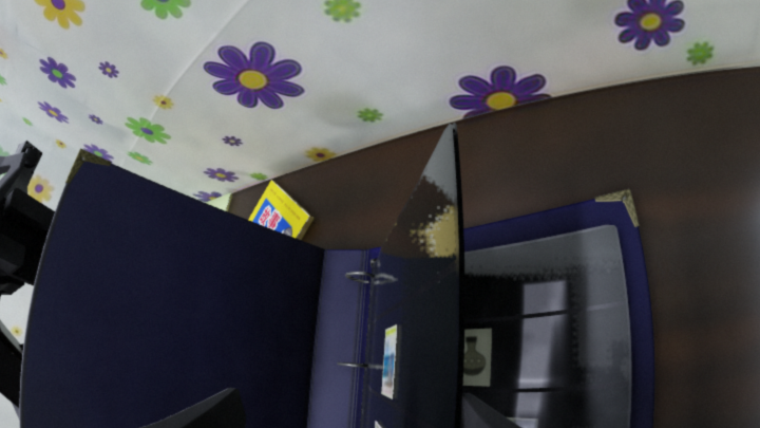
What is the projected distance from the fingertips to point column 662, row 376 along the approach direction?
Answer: That'd be 4.5 cm.
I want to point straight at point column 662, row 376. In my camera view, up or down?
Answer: Down, in its own frame.
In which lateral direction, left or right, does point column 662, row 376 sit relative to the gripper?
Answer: I'd say right.
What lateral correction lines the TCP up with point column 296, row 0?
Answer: Best guess: 4.8 cm to the left.
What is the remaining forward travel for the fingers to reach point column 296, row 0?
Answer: Still 15.7 cm.
